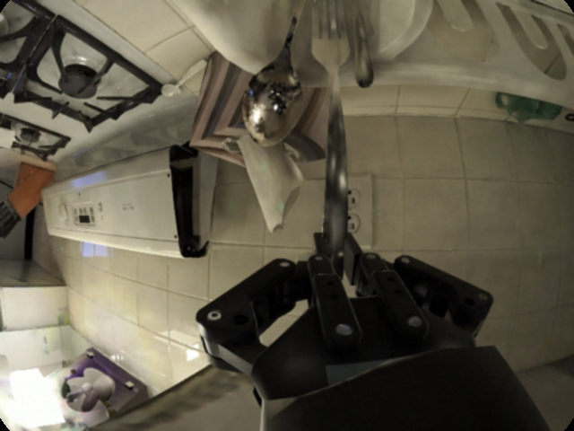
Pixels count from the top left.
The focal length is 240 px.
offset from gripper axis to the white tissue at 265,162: 5 centimeters to the left, then 5 centimeters up
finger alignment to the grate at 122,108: 35 centimeters to the left, then 16 centimeters up
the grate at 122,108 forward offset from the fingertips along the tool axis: 24 centimeters
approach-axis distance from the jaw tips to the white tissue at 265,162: 5 centimeters
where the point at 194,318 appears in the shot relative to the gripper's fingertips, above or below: below
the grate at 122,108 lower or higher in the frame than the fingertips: higher
